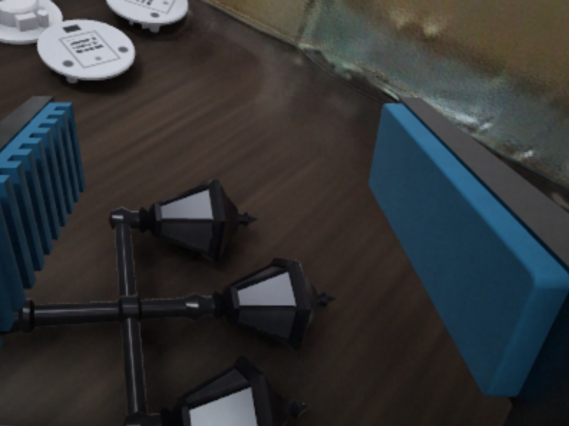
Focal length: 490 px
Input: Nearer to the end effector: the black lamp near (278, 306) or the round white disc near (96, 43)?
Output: The black lamp is the nearer one.
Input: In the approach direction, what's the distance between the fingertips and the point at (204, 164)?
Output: Looks like 0.089 metres.
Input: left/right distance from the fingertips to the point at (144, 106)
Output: Should be 0.033 metres left.
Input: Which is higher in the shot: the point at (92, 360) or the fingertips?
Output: In the shot, the fingertips appear higher than the point at (92, 360).
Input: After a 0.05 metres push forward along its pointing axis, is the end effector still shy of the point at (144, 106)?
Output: yes
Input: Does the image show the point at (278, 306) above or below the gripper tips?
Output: In the image, the point at (278, 306) is below the gripper tips.
